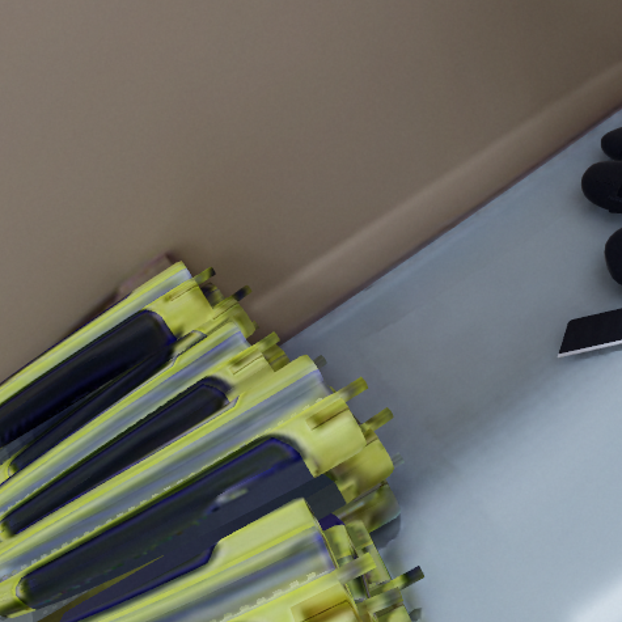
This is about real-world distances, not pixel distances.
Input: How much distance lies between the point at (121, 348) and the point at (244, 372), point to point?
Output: 0.05 m
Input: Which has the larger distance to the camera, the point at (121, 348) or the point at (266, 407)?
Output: the point at (121, 348)
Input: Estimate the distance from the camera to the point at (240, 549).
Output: 0.12 m
